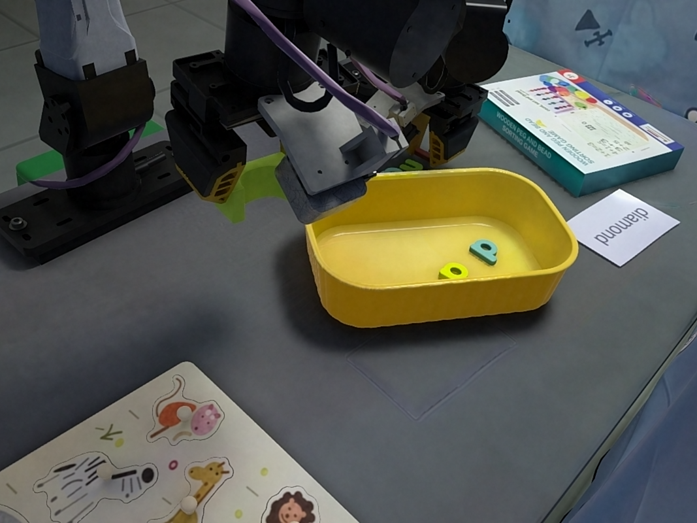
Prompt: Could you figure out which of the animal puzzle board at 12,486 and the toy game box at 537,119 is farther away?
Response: The toy game box.

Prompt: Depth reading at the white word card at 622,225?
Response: 28.4 inches.

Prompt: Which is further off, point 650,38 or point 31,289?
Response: Point 650,38.

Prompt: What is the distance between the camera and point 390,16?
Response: 12.2 inches.

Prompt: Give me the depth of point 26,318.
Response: 21.9 inches.

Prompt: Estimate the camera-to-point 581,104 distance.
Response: 33.7 inches.

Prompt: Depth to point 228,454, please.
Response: 18.6 inches.

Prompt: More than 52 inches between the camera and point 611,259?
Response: No.

